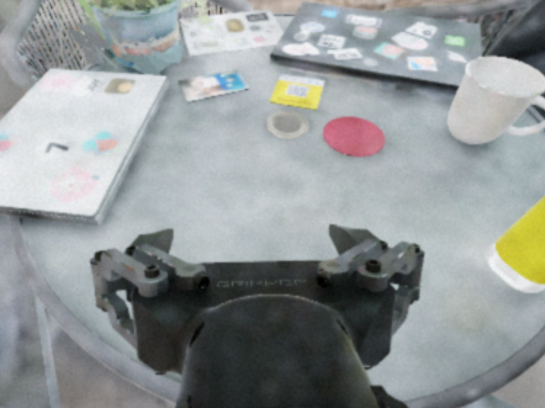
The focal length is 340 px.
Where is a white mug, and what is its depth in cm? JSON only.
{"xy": [493, 93], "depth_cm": 42.9}
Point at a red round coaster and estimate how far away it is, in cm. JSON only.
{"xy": [372, 142], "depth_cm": 51.1}
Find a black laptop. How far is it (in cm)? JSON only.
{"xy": [378, 41], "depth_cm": 65.2}
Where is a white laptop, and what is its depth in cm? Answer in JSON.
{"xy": [95, 147], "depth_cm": 48.2}
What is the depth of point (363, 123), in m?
0.54
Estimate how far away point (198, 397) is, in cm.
6.7
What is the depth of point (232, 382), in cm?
6.5
